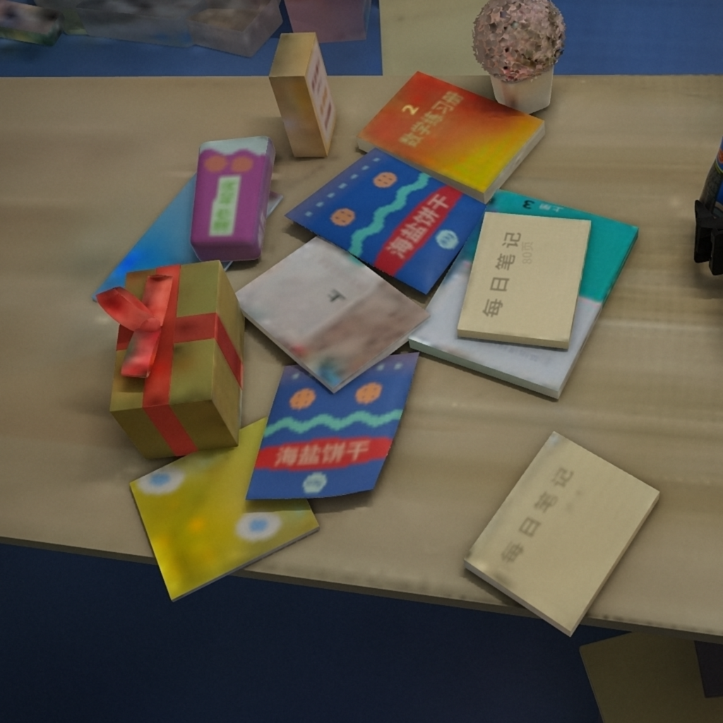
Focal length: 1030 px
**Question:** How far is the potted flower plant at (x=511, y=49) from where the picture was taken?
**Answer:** The depth is 1.4 m.

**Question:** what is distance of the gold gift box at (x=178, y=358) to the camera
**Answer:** It's about 1.2 m away.

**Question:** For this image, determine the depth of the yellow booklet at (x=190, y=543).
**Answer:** 1.2 m.

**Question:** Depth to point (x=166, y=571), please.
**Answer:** The camera is 1.2 m from point (x=166, y=571).

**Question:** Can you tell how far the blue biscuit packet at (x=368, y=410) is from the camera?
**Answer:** Close to 1.3 m.

